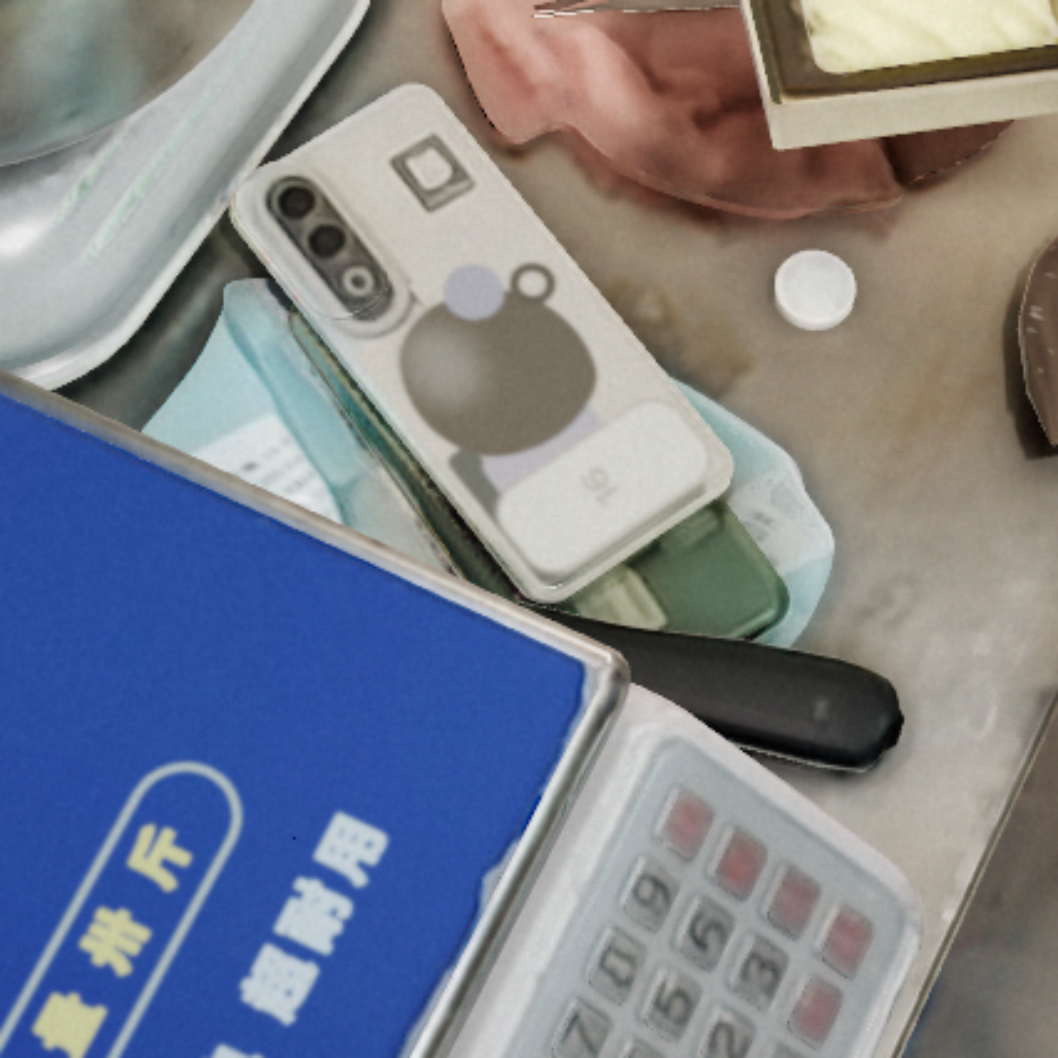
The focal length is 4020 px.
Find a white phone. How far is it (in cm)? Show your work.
Location: (488, 401)
Edge pixels: (320, 134), (644, 546)
Size in pixels = √((644 - 320)² + (546 - 134)²) = 524 px
Actual size ≈ 16.2 cm
Depth = focal length · actual size / size in pixels = 4020 · 16.2 / 524 = 124.3 cm
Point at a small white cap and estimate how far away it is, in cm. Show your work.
Location: (805, 281)
Edge pixels: (772, 290), (856, 290)
Size in pixels = 856 - 772 = 84 px
Actual size ≈ 2.6 cm
Depth = focal length · actual size / size in pixels = 4020 · 2.6 / 84 = 124.4 cm
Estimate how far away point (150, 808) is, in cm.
102.3
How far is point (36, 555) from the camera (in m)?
1.052
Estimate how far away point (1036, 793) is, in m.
1.985
